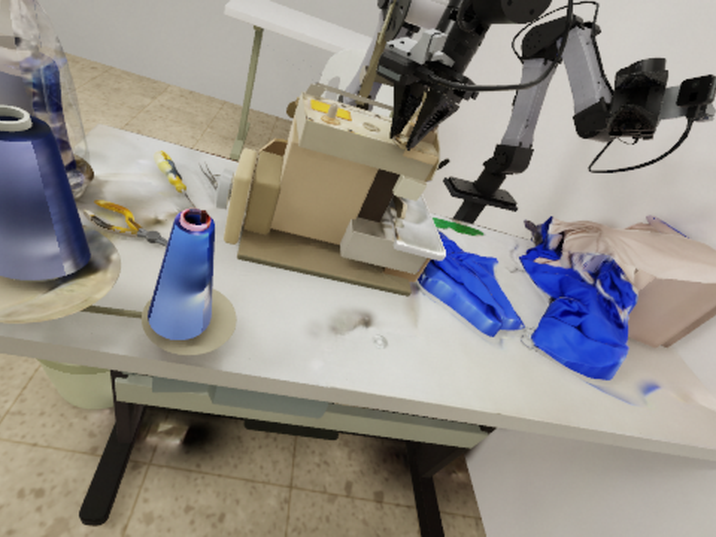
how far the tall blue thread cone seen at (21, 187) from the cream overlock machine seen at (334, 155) 36 centimeters
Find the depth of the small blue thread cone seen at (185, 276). 35 centimeters
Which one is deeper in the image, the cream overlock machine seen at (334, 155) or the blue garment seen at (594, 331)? The blue garment
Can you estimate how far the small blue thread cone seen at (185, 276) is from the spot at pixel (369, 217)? 34 centimeters
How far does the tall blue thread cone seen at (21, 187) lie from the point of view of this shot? 27 centimeters
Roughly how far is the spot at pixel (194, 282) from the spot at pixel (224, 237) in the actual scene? 25 centimeters
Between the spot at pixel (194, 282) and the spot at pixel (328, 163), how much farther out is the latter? 19 centimeters
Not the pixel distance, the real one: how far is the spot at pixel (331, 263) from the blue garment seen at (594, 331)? 48 centimeters
